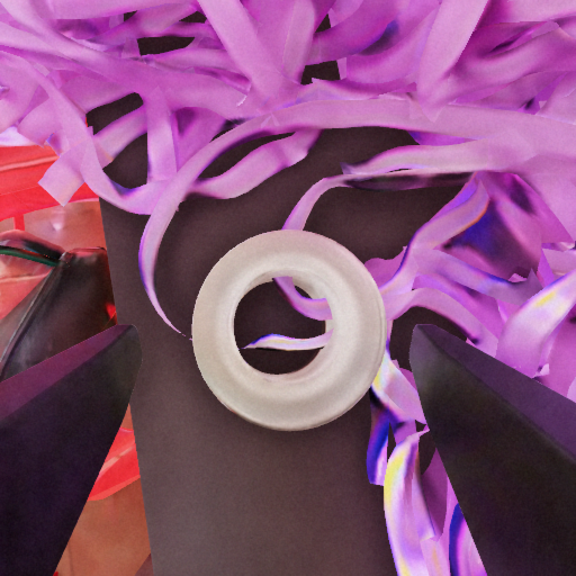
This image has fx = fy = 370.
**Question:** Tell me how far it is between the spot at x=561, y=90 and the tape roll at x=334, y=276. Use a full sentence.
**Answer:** The spot at x=561, y=90 and the tape roll at x=334, y=276 are 2.9 in apart.

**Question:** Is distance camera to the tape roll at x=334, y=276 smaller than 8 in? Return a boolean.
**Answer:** True

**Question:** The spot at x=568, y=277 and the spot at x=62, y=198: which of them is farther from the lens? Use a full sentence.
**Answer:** Between the spot at x=62, y=198 and the spot at x=568, y=277, the one that lies farther from the camera is the spot at x=62, y=198.

